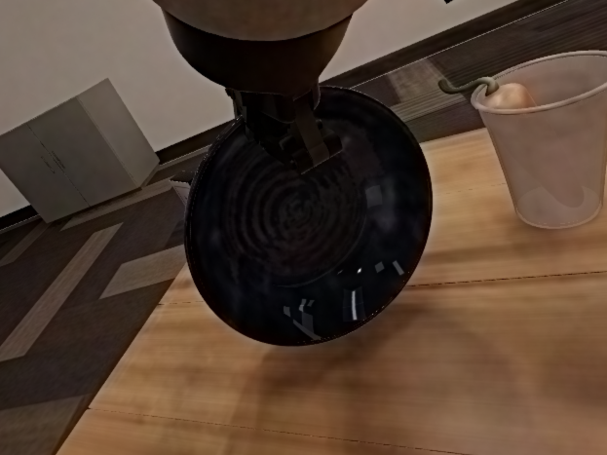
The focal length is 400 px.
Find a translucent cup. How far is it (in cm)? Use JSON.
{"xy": [546, 136], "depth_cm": 31.1}
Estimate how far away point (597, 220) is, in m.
0.353
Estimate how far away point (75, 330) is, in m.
1.653
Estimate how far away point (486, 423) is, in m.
0.262
